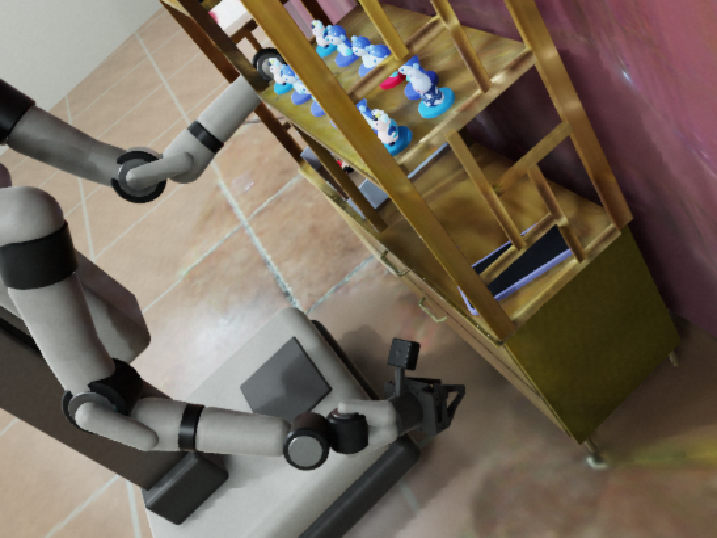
distance camera to the figurine seen at (427, 105)	0.82 m.
further back: the point at (545, 482) or the point at (49, 452)	The point at (49, 452).
farther of the point at (277, 459) and the point at (233, 288)	The point at (233, 288).
distance camera to the point at (443, 490)	1.31 m.
the point at (374, 428)/the point at (329, 370) closer to camera	The point at (374, 428).
